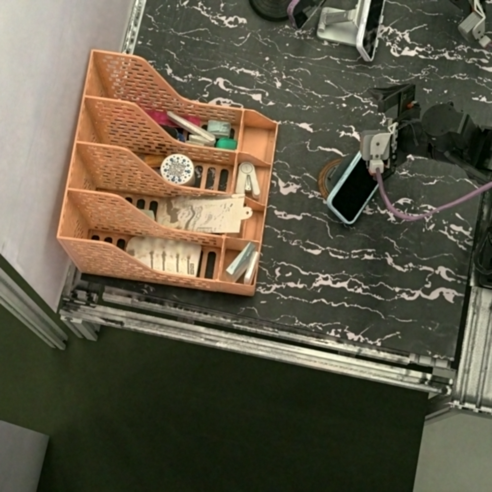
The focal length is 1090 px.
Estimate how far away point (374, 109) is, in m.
2.09
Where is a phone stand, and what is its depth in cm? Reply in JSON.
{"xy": [325, 180], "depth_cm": 204.6}
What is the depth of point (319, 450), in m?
2.24
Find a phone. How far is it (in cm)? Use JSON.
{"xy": [367, 17], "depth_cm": 204.4}
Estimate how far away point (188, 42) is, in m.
2.12
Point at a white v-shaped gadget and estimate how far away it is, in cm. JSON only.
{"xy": [246, 182], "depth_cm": 200.9}
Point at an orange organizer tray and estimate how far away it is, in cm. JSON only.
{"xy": [261, 144], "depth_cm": 206.8}
